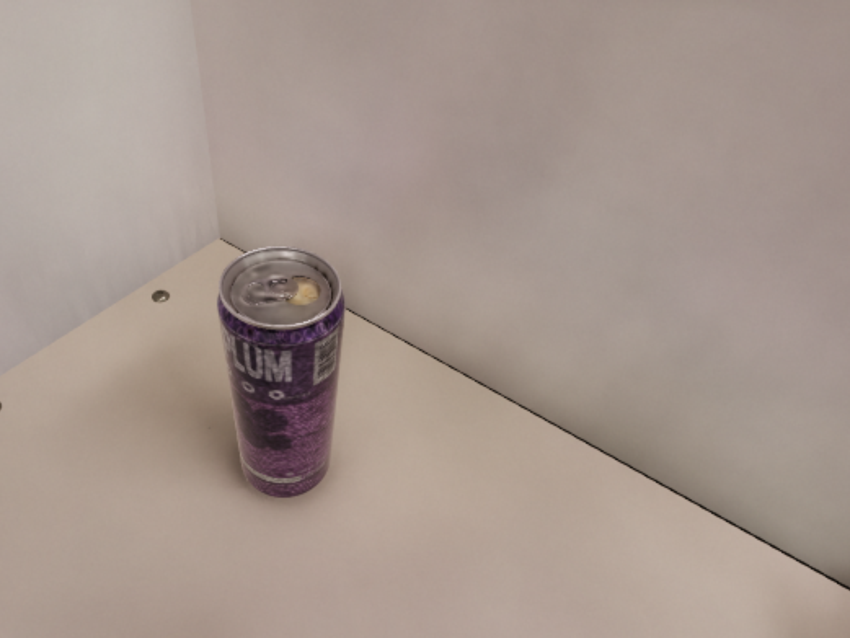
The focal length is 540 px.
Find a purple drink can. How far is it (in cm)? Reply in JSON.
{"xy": [286, 327], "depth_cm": 22.2}
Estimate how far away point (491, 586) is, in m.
0.312
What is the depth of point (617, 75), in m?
0.248
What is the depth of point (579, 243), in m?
0.306
